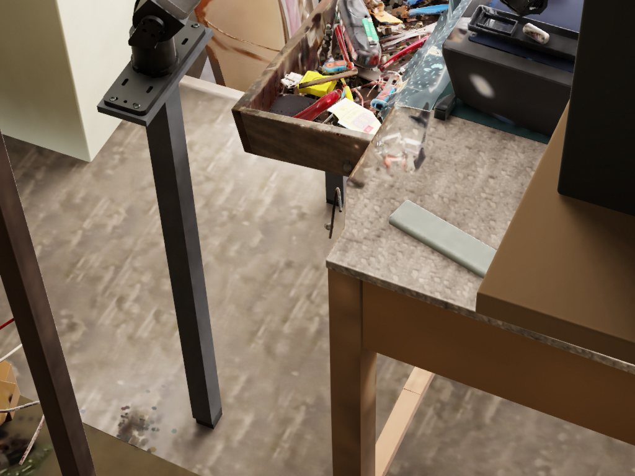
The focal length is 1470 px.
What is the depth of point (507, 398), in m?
2.016
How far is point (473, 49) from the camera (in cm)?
202.9
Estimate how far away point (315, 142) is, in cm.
223.9
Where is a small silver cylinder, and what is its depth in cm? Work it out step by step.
Location: (527, 29)
Edges: (523, 26), (548, 40)
Size in the image = sqrt((548 - 523)^2 + (40 - 26)^2) = 29 px
Actual size: about 3.9 cm
Distance = focal length * actual size / size in the image = 1470 * 3.9 / 29 = 197.7 cm
